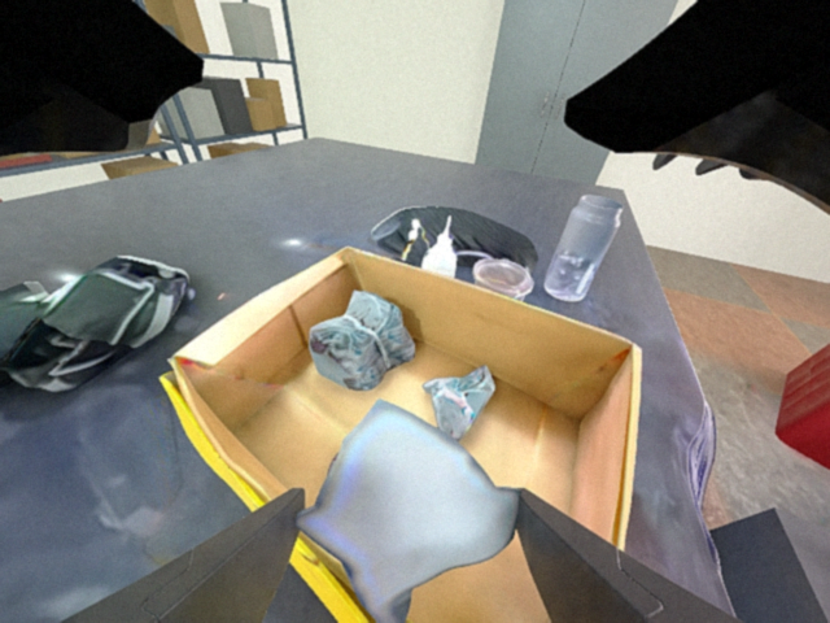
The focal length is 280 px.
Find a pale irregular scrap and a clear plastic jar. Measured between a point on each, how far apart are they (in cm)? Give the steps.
Pale irregular scrap: pixel (428, 484), depth ~ 8.6 cm
Clear plastic jar: pixel (602, 217), depth ~ 42.0 cm
Offset across the image ~ 33.5 cm
Depth offset = 42.0 - 8.6 = 33.4 cm
Straight-line distance = sqrt(offset across the image**2 + depth offset**2) = sqrt(33.5**2 + 33.4**2) = 47.3 cm
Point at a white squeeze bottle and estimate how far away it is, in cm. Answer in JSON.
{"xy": [441, 262], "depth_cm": 42.0}
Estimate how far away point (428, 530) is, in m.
0.088
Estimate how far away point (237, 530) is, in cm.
7.1
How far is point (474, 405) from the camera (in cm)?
25.2
